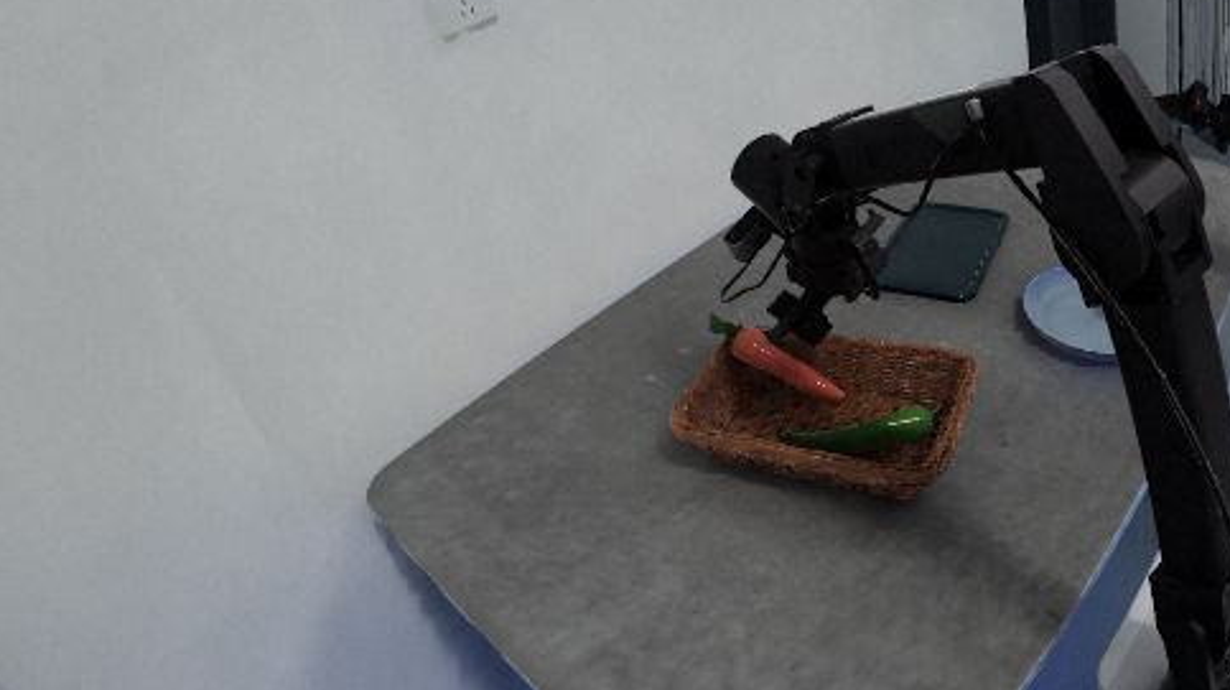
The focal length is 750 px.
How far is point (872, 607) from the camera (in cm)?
61.1
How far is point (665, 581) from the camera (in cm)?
69.6
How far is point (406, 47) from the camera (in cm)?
76.3
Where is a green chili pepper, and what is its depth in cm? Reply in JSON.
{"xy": [915, 423], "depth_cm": 69.9}
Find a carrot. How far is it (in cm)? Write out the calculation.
Position in the image: (760, 352)
Edge pixels: (710, 315), (825, 399)
Size in pixels = √((825 - 710)² + (399 - 315)²) = 142 px
True size ≈ 15.8 cm
Depth = focal length · true size / size in pixels = 750 · 15.8 / 142 = 83.5 cm
